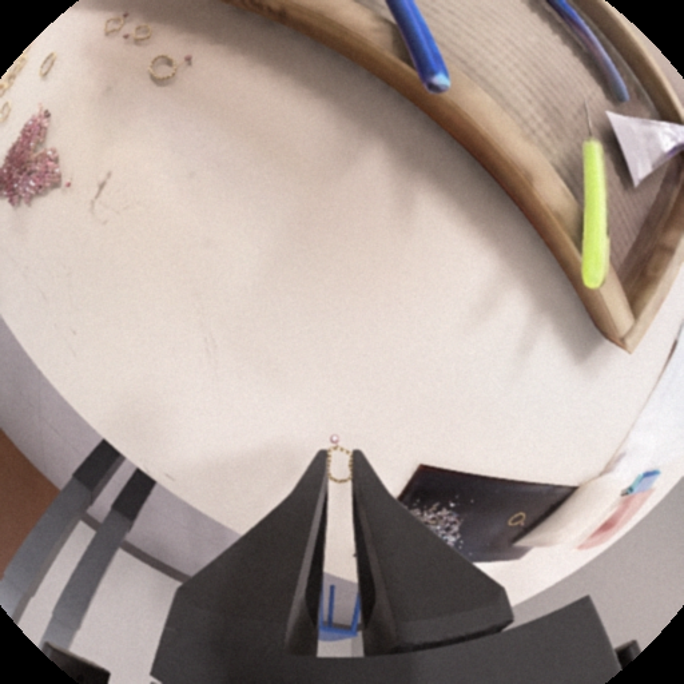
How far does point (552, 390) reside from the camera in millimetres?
128

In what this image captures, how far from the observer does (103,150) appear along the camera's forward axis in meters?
0.08

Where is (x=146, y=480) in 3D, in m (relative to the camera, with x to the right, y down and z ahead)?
(-0.389, 0.275, 0.458)

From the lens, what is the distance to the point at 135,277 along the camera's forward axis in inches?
4.24

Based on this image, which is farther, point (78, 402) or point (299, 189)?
point (78, 402)

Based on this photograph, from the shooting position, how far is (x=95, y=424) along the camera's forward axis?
0.465ft

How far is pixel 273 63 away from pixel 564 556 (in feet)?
1.62

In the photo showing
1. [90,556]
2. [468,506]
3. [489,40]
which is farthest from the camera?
[90,556]

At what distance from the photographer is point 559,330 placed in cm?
11.5

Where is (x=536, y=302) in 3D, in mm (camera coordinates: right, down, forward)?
(85, -17, 110)

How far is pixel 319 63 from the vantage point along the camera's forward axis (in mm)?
76

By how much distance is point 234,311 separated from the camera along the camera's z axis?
0.11 meters

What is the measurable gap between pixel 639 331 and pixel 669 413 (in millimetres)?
164

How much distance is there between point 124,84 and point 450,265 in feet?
0.56

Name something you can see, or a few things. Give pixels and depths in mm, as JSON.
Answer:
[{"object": "black board", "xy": [488, 516], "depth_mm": 163}]

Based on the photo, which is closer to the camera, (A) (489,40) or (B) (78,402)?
(A) (489,40)

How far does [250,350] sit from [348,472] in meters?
0.08

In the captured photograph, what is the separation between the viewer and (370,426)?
0.13 m
